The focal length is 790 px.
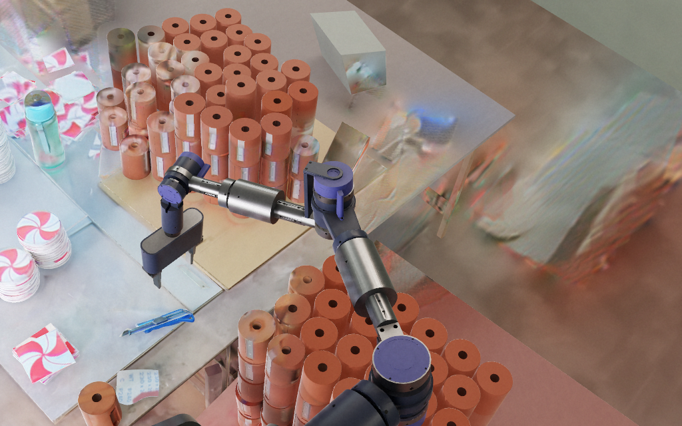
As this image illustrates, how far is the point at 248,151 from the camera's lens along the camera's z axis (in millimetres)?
1945

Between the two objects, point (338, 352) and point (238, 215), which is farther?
point (238, 215)

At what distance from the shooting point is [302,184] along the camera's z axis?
2.135 metres

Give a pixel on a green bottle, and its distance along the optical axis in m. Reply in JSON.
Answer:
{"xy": [48, 146], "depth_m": 2.103}

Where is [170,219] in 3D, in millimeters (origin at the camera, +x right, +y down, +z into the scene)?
(-359, 13, 1675)

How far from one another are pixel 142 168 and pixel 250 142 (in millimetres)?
398

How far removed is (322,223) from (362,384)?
0.370 m

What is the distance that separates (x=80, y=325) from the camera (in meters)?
1.895

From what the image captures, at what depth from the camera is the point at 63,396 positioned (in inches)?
70.14

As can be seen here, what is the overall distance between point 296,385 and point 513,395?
76.3cm

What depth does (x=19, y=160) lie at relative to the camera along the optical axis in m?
2.187

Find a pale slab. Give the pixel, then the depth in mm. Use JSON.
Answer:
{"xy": [122, 229], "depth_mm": 2078}

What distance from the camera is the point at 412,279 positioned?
2.398 metres

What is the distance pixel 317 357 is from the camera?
64.56 inches

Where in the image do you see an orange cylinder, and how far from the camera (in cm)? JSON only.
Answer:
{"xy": [314, 378], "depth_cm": 160.9}

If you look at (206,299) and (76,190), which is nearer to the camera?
(206,299)

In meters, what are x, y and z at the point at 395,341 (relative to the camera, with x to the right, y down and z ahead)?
(0.089, 0.208, 1.282)

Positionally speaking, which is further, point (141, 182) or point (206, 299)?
point (141, 182)

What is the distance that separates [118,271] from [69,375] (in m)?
0.299

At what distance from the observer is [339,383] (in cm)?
160.8
